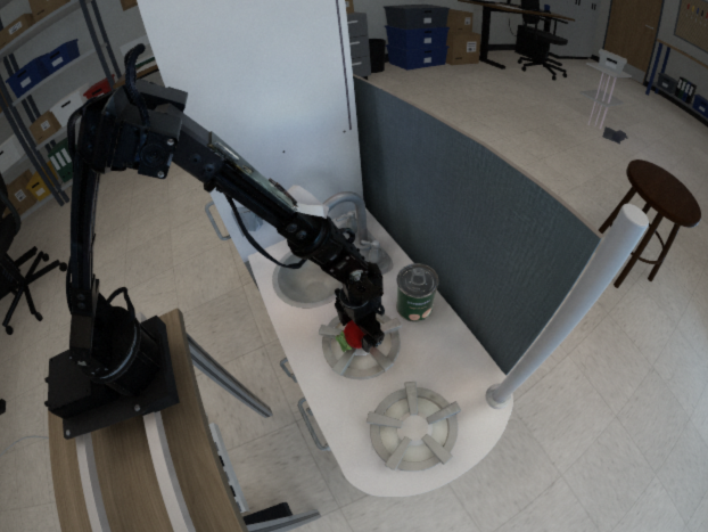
which is deeper the spout located at [361, 230] or the spot at [165, 514]

the spout located at [361, 230]

Taking 400 mm as the threshold, is the tin can located at [413, 301] beyond it from the camera? Write 1 for yes and 0 for no.

1

Give me the depth of the spot at [343, 56].

476 mm

Tell me the distance from the camera to the spot at [195, 169].

207 mm

